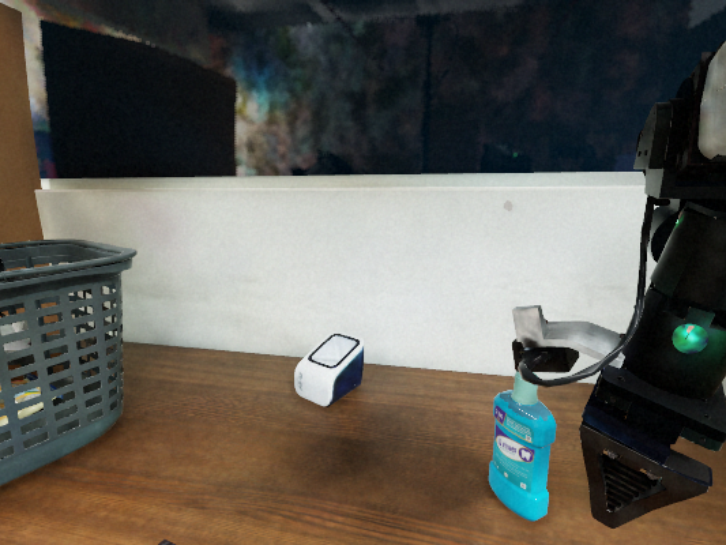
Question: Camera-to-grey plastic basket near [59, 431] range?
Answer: approximately 61.0 cm

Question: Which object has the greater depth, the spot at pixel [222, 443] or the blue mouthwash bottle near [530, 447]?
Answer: the spot at pixel [222, 443]

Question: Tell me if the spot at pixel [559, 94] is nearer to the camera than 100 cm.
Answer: yep

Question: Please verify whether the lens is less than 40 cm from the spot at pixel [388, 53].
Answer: nope

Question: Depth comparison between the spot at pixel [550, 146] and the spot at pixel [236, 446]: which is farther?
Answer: the spot at pixel [550, 146]

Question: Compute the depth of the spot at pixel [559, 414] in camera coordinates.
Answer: approximately 66.8 cm

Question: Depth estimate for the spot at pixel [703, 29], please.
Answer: approximately 63.5 cm

